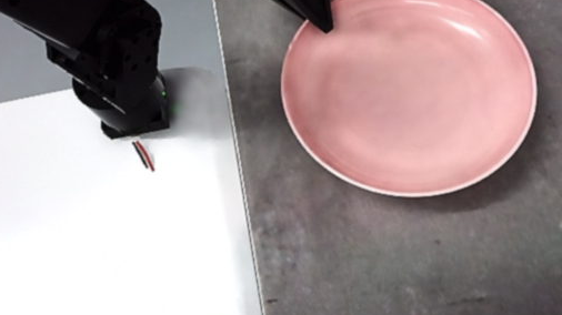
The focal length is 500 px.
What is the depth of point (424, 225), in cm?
40.7
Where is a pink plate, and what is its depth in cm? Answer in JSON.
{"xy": [430, 98], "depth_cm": 41.5}
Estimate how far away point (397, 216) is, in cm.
41.2
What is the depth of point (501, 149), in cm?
37.9
